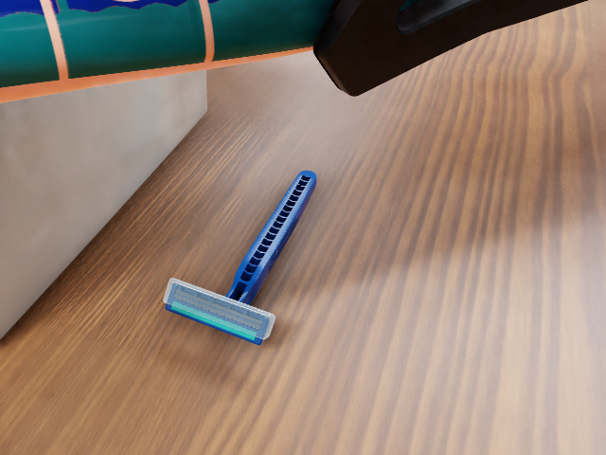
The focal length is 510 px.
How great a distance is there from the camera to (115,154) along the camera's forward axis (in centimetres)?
22.8

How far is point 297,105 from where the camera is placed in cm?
33.3

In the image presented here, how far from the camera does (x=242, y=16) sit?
8.9 centimetres

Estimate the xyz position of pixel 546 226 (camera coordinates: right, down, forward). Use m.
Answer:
(0.129, -0.001, 0.273)

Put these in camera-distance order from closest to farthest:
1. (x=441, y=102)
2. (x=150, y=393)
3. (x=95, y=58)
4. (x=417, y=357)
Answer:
(x=95, y=58) → (x=150, y=393) → (x=417, y=357) → (x=441, y=102)

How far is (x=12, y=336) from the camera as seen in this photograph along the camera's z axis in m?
0.192

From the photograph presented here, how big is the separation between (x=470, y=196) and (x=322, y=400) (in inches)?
5.96

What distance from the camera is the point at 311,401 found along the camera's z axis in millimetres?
187

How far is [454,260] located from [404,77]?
0.182 m

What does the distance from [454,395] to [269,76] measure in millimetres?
247

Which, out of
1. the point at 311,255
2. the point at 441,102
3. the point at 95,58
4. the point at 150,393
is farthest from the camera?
the point at 441,102

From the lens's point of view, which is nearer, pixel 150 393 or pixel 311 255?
pixel 150 393

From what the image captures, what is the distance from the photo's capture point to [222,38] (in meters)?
0.088

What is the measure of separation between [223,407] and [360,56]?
5.23 inches

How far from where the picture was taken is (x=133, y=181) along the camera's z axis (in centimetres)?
25.0

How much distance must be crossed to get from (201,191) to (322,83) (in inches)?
5.53

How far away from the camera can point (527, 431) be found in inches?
7.38

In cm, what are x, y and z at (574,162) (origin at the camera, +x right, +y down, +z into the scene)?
(16.9, -4.0, 32.0)

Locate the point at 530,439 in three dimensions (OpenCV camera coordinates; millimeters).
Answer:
(82, 76, 185)

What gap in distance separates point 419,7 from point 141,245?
0.553ft

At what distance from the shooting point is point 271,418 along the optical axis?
180mm

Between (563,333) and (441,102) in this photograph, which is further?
(441,102)

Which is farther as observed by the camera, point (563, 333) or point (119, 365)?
point (563, 333)
